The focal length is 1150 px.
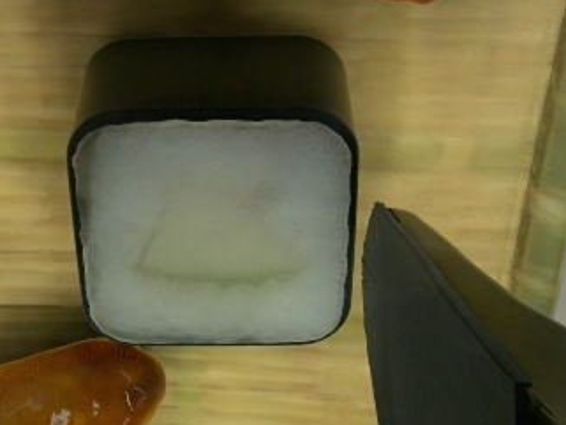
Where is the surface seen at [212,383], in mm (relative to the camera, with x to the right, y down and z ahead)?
(-13, 31, 210)

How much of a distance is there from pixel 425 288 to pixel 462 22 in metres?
0.064

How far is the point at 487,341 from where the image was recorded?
10.3 cm

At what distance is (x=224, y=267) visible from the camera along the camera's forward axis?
16.7 cm

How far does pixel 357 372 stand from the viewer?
0.209 m

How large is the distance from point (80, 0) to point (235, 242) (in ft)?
0.140

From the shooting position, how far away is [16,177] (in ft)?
0.608

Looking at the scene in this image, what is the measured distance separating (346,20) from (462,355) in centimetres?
7.6

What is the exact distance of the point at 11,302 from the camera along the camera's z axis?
0.654 feet

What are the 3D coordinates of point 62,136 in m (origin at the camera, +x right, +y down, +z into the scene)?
(-0.035, -0.012, 0.182)

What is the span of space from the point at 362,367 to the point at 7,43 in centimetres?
8.6

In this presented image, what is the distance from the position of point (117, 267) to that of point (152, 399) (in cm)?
3.7

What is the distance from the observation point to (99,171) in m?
0.157

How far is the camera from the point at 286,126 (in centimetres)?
15.3

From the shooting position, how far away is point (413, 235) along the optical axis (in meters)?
0.139

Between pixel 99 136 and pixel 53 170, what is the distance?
0.112 ft

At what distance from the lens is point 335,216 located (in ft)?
0.532

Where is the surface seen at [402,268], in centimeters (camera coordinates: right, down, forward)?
(1.4, 0.6, 13.4)
